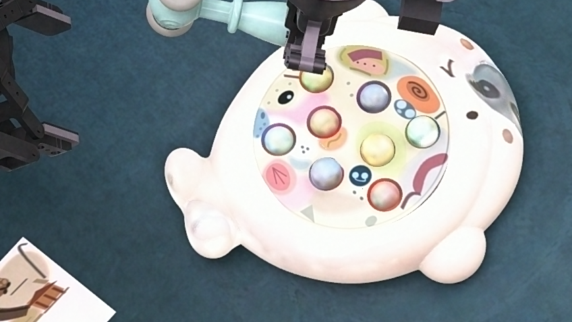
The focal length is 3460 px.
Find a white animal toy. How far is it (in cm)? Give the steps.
Pixel: (378, 197)
Edges: (223, 115), (519, 174)
Size in the image = sqrt((519 - 223)^2 + (174 - 115)^2) = 302 px
True size ≈ 22.0 cm
Distance = focal length * true size / size in the image = 3460 * 22.0 / 302 = 252.1 cm
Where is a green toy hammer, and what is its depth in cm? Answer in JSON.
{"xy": [266, 23], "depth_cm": 242.7}
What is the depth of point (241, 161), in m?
2.51
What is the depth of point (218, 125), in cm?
257.3
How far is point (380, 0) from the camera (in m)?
2.60
